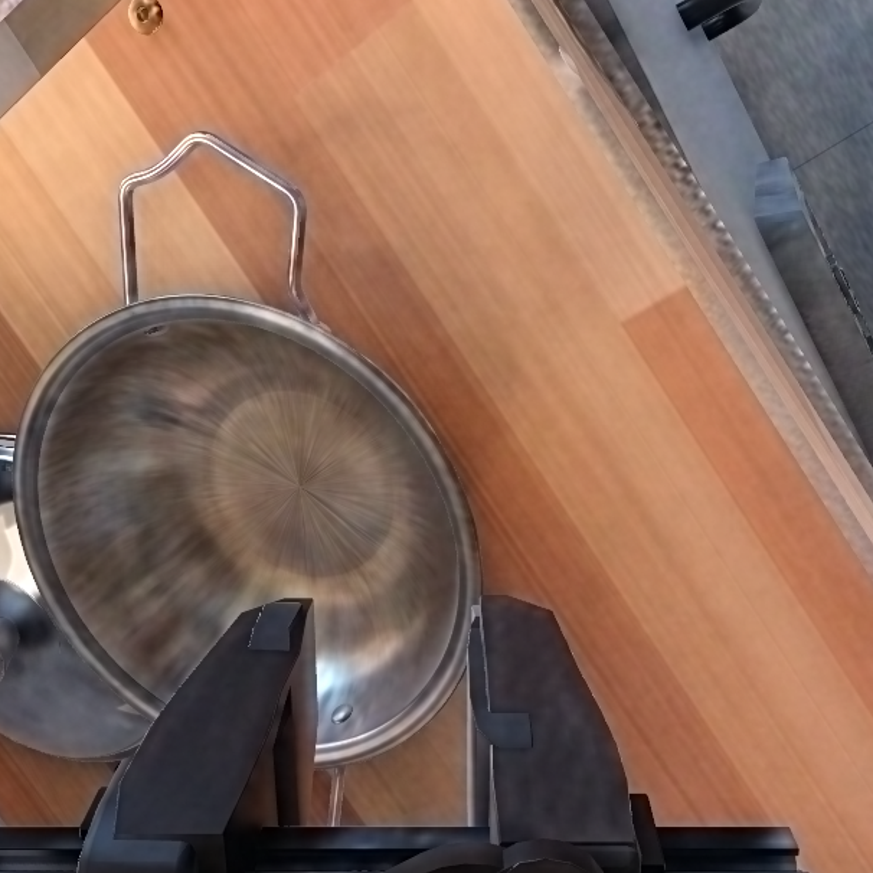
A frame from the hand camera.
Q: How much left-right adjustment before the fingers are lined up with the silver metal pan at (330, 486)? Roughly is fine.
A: Roughly 2 cm left for the silver metal pan at (330, 486).
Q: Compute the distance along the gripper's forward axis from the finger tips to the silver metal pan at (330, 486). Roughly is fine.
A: Still 6 cm.
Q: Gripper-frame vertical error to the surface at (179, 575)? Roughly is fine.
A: The up/down offset of the surface at (179, 575) from the tool axis, in gripper coordinates, is 2 cm down.
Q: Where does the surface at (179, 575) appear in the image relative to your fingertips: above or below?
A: In the image, the surface at (179, 575) is above the fingertips.
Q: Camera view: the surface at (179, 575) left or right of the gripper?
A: Left!
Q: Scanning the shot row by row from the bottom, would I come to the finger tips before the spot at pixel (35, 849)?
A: No.
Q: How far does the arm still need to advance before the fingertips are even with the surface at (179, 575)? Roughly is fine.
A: Around 6 cm to go.
